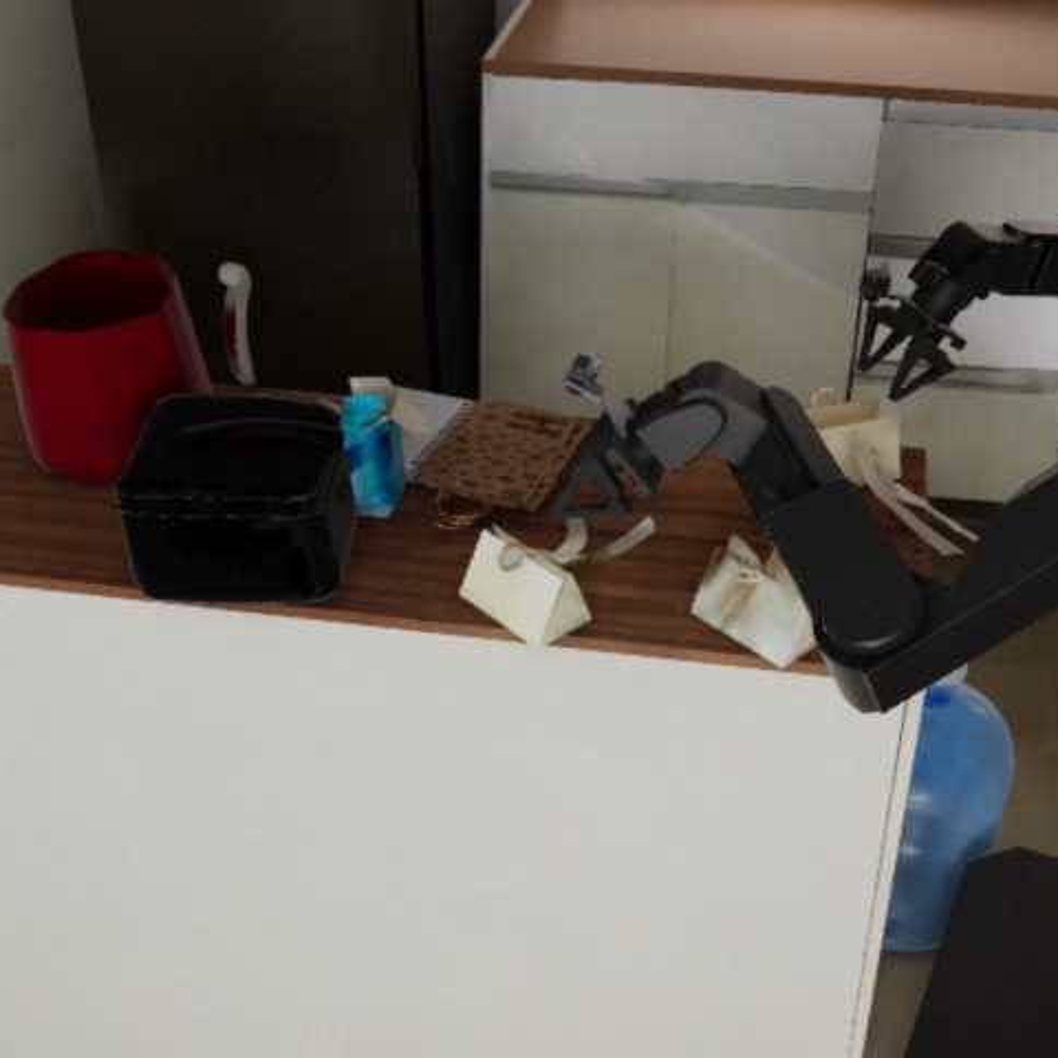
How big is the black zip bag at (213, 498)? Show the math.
Physical size ≈ 26.1 cm
Endpoints: (116, 498), (354, 498)
Size in pixels = 354 − 116 = 238 px
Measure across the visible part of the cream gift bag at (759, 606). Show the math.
Physical size ≈ 8.4 cm
Endpoints: (738, 641), (779, 575)
Size in pixels = √((779 − 738)² + (641 − 575)²) = 78 px
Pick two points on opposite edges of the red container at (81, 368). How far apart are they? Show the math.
Physical size ≈ 21.7 cm
Endpoints: (15, 386), (196, 337)
Size in pixels = √((196 − 15)² + (386 − 337)²) = 188 px
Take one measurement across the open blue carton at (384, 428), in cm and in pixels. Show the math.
Physical size ≈ 14.7 cm
Endpoints: (384, 377), (384, 504)
Size in pixels = 504 − 377 = 127 px
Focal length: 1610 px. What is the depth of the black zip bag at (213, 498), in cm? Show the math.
Depth = focal length × physical size / size in pixels = 1610 × 26.1 / 238 = 176.6 cm
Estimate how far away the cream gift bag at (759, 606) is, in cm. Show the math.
Depth = focal length × physical size / size in pixels = 1610 × 8.4 / 78 = 173.4 cm
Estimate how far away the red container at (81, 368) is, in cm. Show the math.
Depth = focal length × physical size / size in pixels = 1610 × 21.7 / 188 = 185.8 cm
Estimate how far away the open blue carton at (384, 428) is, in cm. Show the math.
Depth = focal length × physical size / size in pixels = 1610 × 14.7 / 127 = 186.4 cm
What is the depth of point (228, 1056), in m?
2.179
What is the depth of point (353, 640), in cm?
172.8
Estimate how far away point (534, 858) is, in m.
1.867
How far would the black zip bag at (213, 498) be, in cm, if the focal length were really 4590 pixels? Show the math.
Depth = focal length × physical size / size in pixels = 4590 × 26.1 / 238 = 503.4 cm
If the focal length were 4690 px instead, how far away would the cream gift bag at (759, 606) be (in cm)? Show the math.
Depth = focal length × physical size / size in pixels = 4690 × 8.4 / 78 = 505.1 cm
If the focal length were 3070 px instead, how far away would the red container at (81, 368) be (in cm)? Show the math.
Depth = focal length × physical size / size in pixels = 3070 × 21.7 / 188 = 354.4 cm
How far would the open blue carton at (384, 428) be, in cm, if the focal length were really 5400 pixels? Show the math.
Depth = focal length × physical size / size in pixels = 5400 × 14.7 / 127 = 625.0 cm
